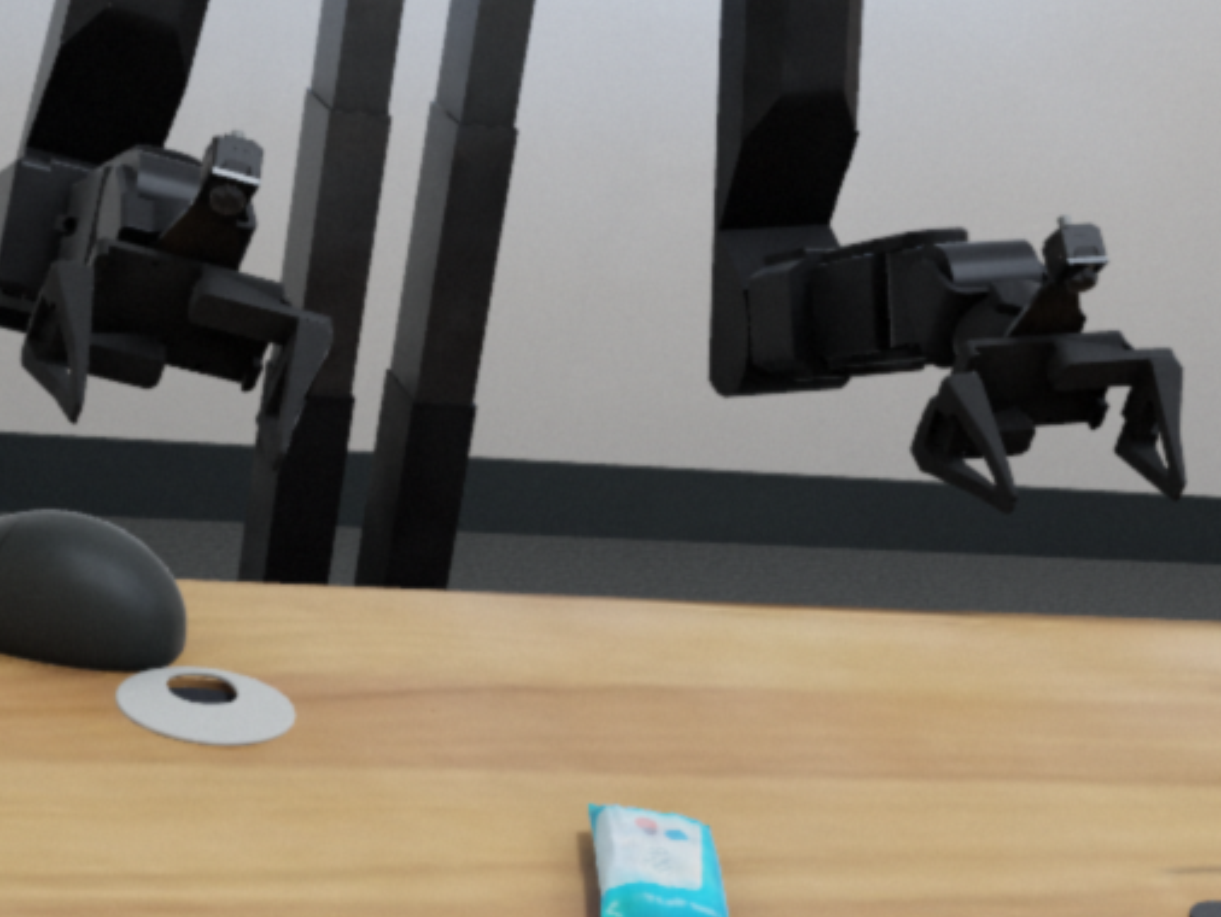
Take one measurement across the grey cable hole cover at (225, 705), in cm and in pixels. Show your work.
Actual span ≈ 6.9 cm
Edge pixels: (115, 705), (291, 705)
Span in pixels = 291 − 115 = 176 px
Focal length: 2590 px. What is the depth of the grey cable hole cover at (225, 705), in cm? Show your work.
Distance from the camera = focal length × actual span / span in pixels = 2590 × 6.9 / 176 = 101.5 cm
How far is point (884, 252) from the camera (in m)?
1.616
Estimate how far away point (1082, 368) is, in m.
1.453
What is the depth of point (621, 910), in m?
0.860
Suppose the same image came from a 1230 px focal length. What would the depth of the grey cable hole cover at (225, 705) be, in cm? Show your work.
Distance from the camera = focal length × actual span / span in pixels = 1230 × 6.9 / 176 = 48.2 cm
